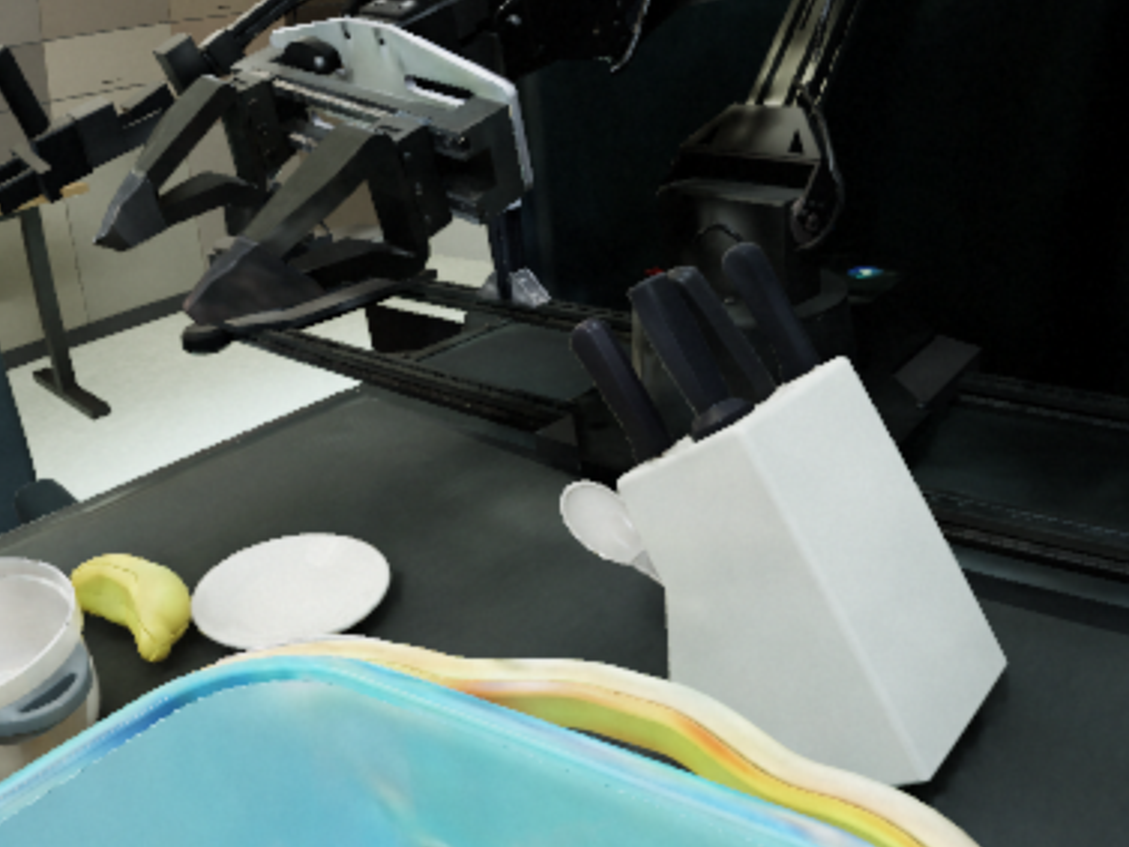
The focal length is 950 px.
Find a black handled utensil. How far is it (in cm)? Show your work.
Pixel: (666, 309)
Edge pixels: (649, 278), (724, 427)
Apparent size = √((724 − 649)² + (427 − 278)²) = 167 px
Real size ≈ 5.3 cm
Depth = focal length × real size / apparent size = 950 × 5.3 / 167 = 30.1 cm
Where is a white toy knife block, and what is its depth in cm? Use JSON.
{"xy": [750, 558], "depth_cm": 29.6}
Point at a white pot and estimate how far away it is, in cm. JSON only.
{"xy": [13, 647], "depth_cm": 36.8}
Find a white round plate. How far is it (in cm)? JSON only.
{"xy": [253, 588], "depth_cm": 44.1}
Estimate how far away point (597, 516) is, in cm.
35.1
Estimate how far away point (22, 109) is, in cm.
63.9
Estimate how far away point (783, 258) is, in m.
0.491
